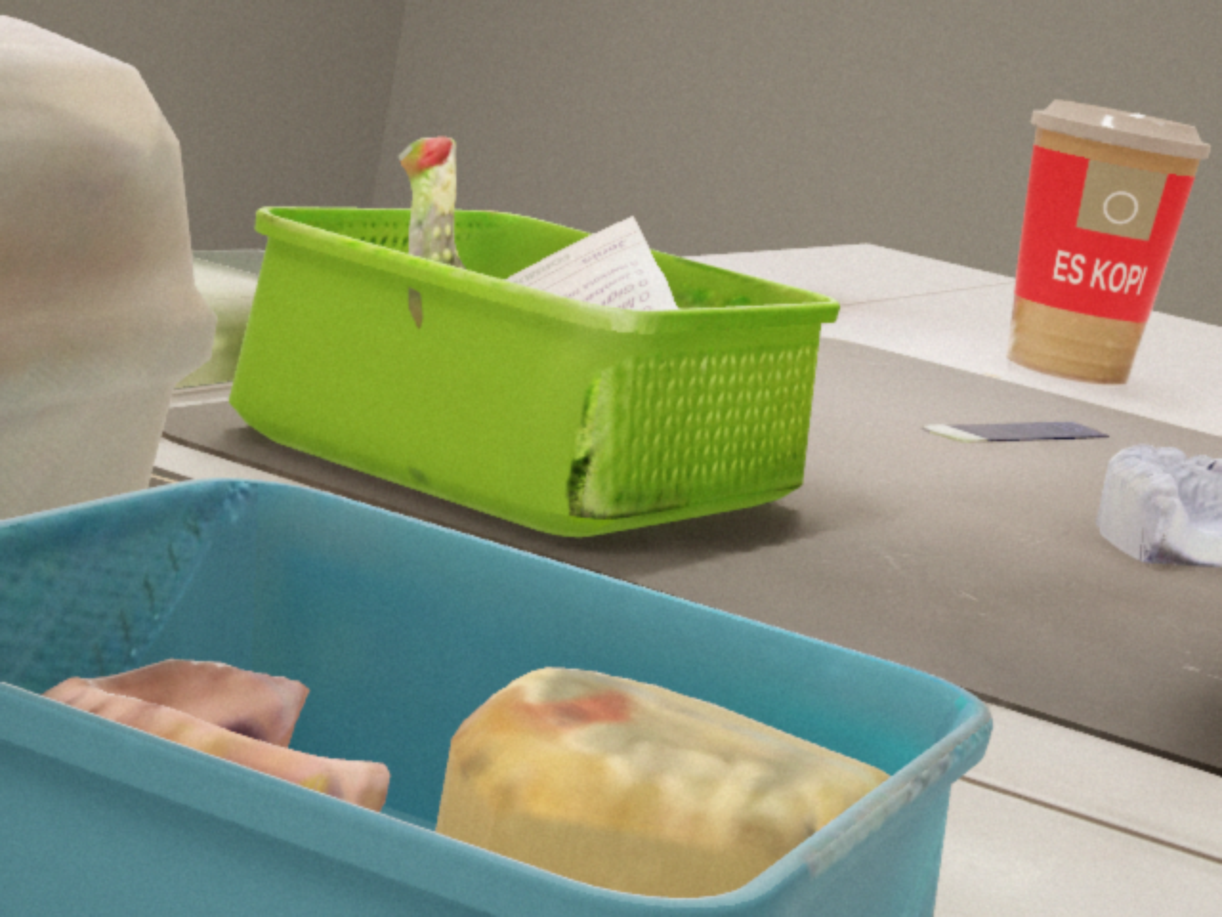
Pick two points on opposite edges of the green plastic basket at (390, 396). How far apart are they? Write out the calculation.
Real size ≈ 17.1 cm
Edge pixels: (253, 300), (807, 445)
Size in the image = √((807 - 253)² + (445 - 300)²) = 573 px
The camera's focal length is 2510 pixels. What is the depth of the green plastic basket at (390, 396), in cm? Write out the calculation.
Depth = focal length · real size / size in the image = 2510 · 17.1 / 573 = 74.9 cm
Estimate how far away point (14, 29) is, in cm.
46.2
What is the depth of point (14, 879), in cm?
30.3
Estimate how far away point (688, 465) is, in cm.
70.7
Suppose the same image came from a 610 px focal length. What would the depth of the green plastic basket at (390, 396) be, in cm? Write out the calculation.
Depth = focal length · real size / size in the image = 610 · 17.1 / 573 = 18.2 cm
